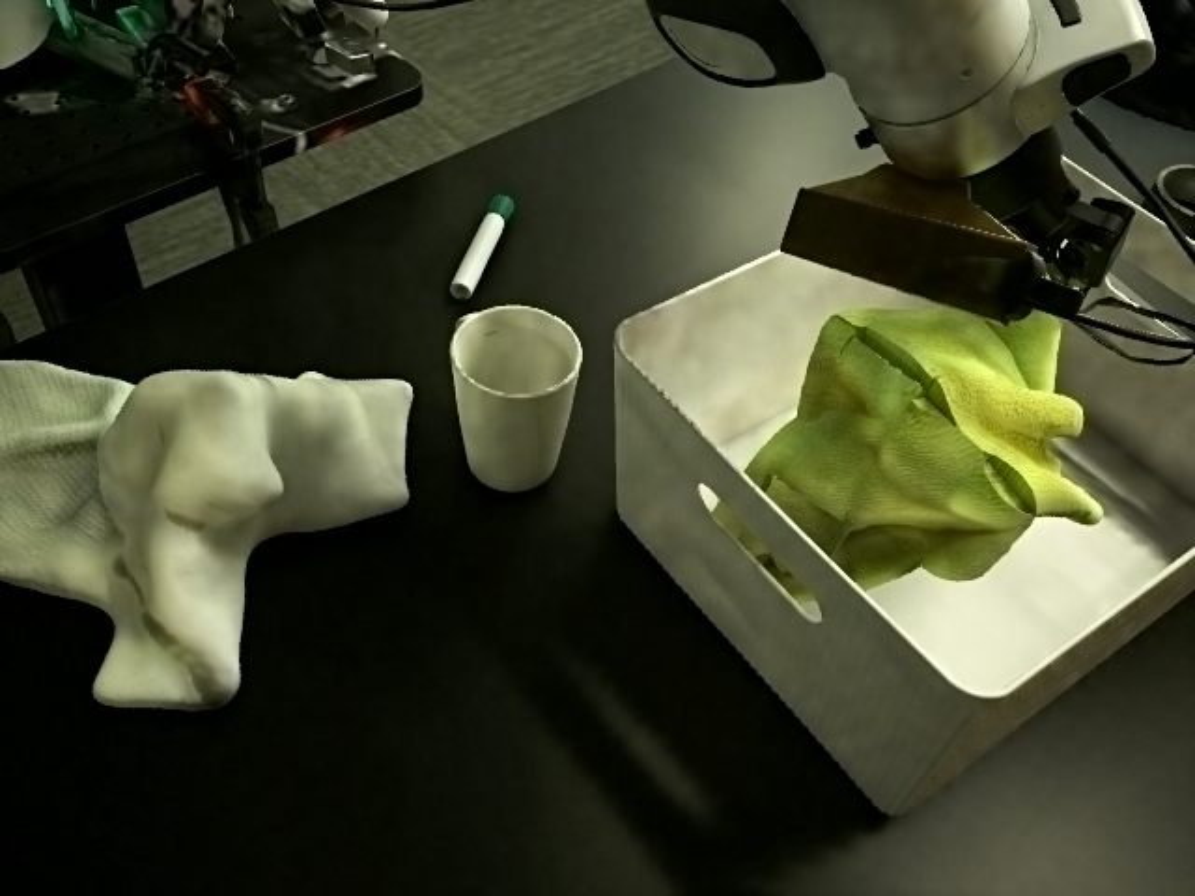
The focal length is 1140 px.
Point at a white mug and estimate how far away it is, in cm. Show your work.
Pixel: (518, 359)
Edge pixels: (516, 306), (516, 492)
Apparent size = 492 − 306 = 186 px
True size ≈ 12.4 cm
Depth = focal length × true size ÷ apparent size = 1140 × 12.4 ÷ 186 = 76.0 cm
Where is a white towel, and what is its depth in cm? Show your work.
Pixel: (170, 499)
Edge pixels: (193, 711), (207, 371)
Apparent size = √((207 − 193)² + (711 − 371)²) = 340 px
True size ≈ 19.3 cm
Depth = focal length × true size ÷ apparent size = 1140 × 19.3 ÷ 340 = 64.7 cm
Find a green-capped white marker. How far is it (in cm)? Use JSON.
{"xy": [473, 254], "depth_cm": 90.4}
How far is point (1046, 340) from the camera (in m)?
0.69
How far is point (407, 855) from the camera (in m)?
0.61
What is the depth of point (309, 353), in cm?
84.4
